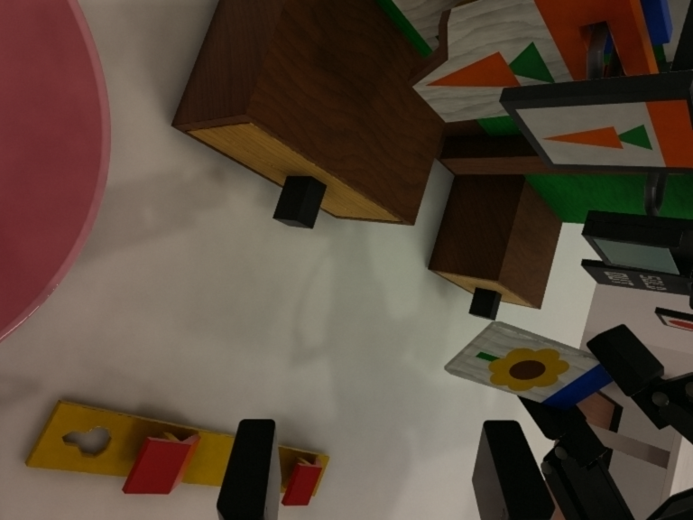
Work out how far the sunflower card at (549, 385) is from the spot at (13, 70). about 21.0 centimetres
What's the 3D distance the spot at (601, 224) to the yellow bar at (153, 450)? about 20.9 centimetres
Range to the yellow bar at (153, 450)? about 20.9 centimetres
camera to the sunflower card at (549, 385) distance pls about 16.4 centimetres
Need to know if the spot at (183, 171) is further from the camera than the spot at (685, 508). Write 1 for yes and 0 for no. 1
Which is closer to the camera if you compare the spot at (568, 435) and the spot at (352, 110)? the spot at (568, 435)
